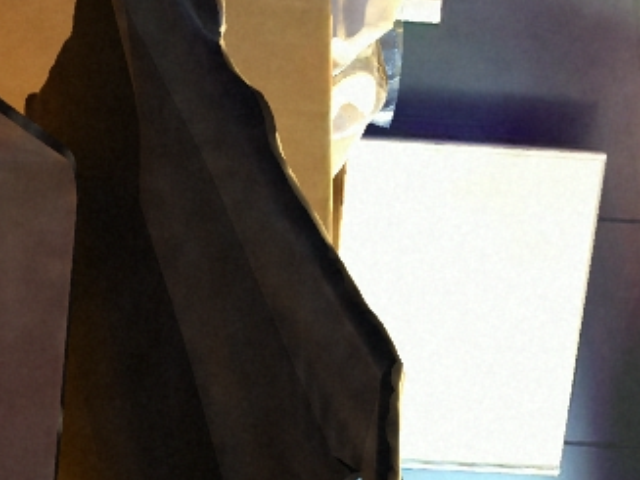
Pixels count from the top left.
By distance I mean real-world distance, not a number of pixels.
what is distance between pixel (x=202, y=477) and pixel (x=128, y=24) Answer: About 17.4 cm
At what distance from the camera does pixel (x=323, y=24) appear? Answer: About 65.8 cm
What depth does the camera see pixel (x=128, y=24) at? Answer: About 31.2 cm
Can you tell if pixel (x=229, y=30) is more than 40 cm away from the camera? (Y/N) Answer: Y
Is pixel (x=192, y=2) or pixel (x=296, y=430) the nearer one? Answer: Pixel (x=192, y=2)
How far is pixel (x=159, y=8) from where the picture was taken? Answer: About 21.9 cm
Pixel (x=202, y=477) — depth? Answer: About 38.5 cm
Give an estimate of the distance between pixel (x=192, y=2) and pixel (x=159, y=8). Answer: About 4.2 cm
